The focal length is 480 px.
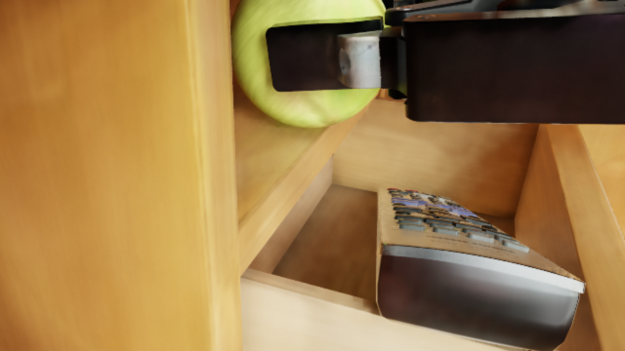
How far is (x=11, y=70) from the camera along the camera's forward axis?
10.7 centimetres

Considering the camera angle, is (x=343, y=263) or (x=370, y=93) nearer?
(x=370, y=93)

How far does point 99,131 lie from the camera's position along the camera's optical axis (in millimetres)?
106

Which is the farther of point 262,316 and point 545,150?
point 545,150

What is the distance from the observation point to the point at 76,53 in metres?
0.099

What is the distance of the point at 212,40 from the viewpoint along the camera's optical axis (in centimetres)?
9.7

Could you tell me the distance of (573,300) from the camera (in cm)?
11.5

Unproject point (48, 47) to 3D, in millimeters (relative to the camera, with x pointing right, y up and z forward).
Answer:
(-56, 27, 101)

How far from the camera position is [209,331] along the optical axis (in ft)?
0.404

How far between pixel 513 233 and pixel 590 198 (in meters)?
0.109

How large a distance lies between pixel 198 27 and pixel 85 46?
26 millimetres

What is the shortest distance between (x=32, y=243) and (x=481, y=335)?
0.403 feet

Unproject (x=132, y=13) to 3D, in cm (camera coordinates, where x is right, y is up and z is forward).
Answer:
(-3.4, 3.1, 9.1)

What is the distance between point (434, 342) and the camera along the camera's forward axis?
0.416 feet

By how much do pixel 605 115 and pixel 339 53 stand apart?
0.075 meters

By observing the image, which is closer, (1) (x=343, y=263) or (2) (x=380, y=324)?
(2) (x=380, y=324)

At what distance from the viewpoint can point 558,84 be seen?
114 mm

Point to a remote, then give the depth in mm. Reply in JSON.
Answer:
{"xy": [435, 287], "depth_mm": 119}
